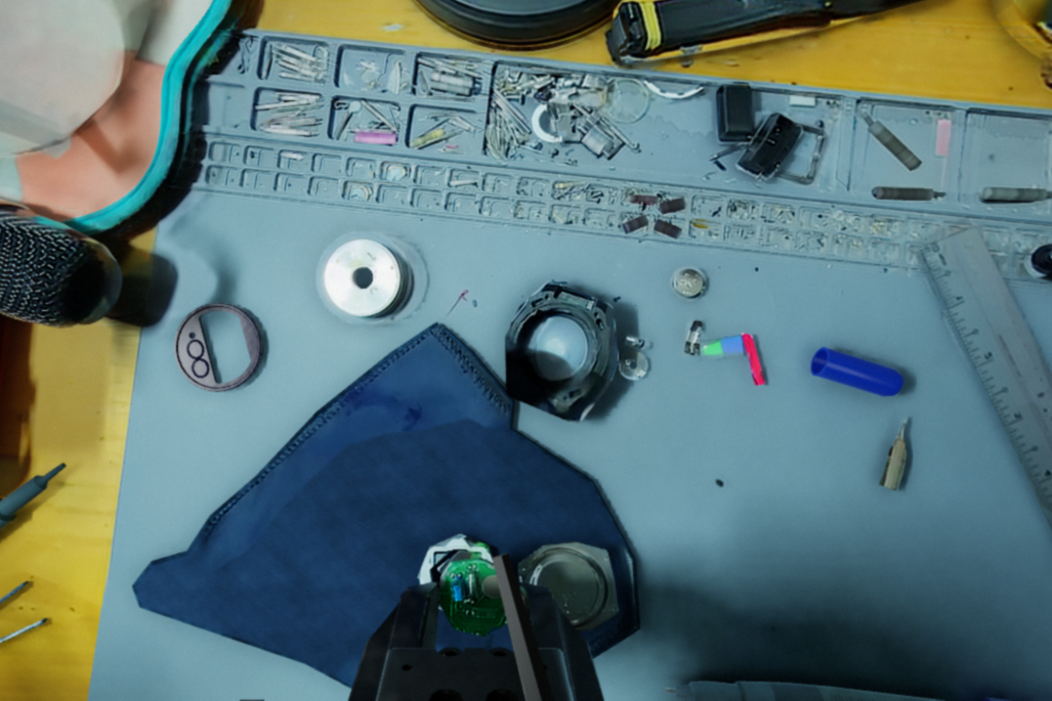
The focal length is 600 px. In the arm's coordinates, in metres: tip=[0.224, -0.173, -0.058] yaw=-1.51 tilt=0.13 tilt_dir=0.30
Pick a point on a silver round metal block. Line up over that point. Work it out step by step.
Silver round metal block: at (371, 255)
Going straight down, the gripper lands at: (480, 567)
Offset right in the picture ≈ -0.041 m
Offset up in the picture ≈ 0.116 m
Picture right, in the arm's axes = (cos(yaw), sin(yaw)) = (cos(-1.51), sin(-1.51)) = (0.061, -0.998)
Picture up, in the arm's axes = (-sin(yaw), cos(yaw)) = (0.998, 0.061)
Move = offset right × picture right + offset up × picture up = -0.041 × (0.061, -0.998) + 0.116 × (0.998, 0.061) = (0.113, 0.048) m
New position = tip + move = (0.224, -0.173) + (0.113, 0.048) = (0.337, -0.125) m
Length of the move = √(0.113² + 0.048²) = 0.123 m
Lined up before the move (within 0.02 m)? 0.123 ≥ 0.02, so no
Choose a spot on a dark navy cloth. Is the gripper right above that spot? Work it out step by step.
Dark navy cloth: at (415, 471)
Going straight down, the gripper lands at: (480, 567)
Offset right in the picture ≈ -0.025 m
Offset up in the picture ≈ 0.035 m
Picture right, in the arm's axes = (cos(yaw), sin(yaw)) = (cos(-1.51), sin(-1.51)) = (0.061, -0.998)
Picture up, in the arm's axes = (-sin(yaw), cos(yaw)) = (0.998, 0.061)
Move = offset right × picture right + offset up × picture up = -0.025 × (0.061, -0.998) + 0.035 × (0.998, 0.061) = (0.033, 0.027) m
New position = tip + move = (0.224, -0.173) + (0.033, 0.027) = (0.257, -0.146) m
Length of the move = √(0.033² + 0.027²) = 0.043 m
Lined up (within 0.02 m)? 0.043 ≥ 0.02, so no
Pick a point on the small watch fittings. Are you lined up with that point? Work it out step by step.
Small watch fittings: at (546, 91)
Going straight down, the gripper lands at: (480, 567)
Offset right in the picture ≈ 0.024 m
Offset up in the picture ≈ 0.178 m
Picture right, in the arm's axes = (cos(yaw), sin(yaw)) = (cos(-1.51), sin(-1.51)) = (0.061, -0.998)
Picture up, in the arm's axes = (-sin(yaw), cos(yaw)) = (0.998, 0.061)
Move = offset right × picture right + offset up × picture up = 0.024 × (0.061, -0.998) + 0.178 × (0.998, 0.061) = (0.179, -0.013) m
New position = tip + move = (0.224, -0.173) + (0.179, -0.013) = (0.403, -0.186) m
Length of the move = √(0.179² + (-0.013)²) = 0.179 m
Lined up (within 0.02 m)? 0.179 ≥ 0.02, so no
